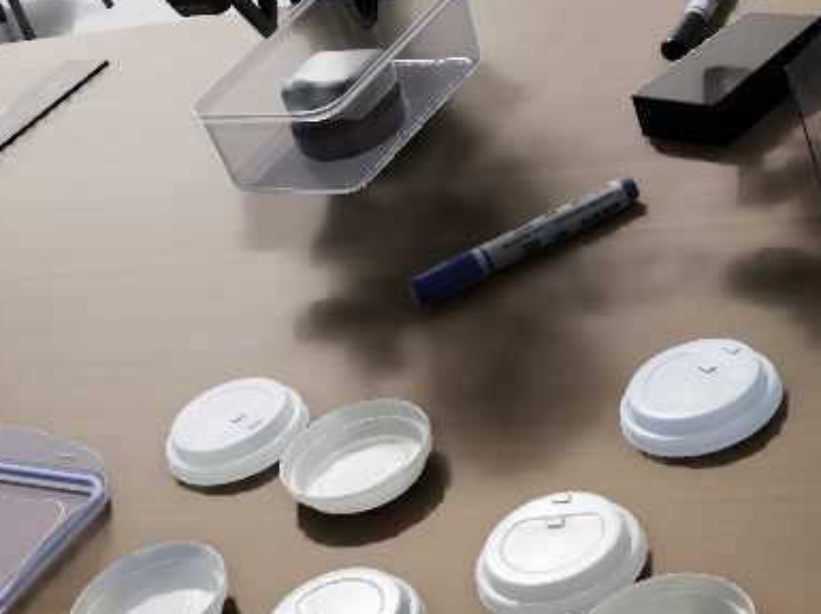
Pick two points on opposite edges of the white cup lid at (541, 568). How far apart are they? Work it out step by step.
Physical span ≈ 8.1 cm
Opposite edges: (486, 605), (627, 511)
Span in pixels = sqrt((627 - 486)^2 + (605 - 511)^2) = 169 px
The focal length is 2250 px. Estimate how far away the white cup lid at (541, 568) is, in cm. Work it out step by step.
Distance = focal length * physical span / span in pixels = 2250 * 8.1 / 169 = 107.8 cm
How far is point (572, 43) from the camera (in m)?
1.526
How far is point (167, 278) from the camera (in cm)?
142.9
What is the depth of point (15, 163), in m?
1.665
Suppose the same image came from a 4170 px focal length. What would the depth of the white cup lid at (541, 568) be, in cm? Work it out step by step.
Distance = focal length * physical span / span in pixels = 4170 * 8.1 / 169 = 199.9 cm
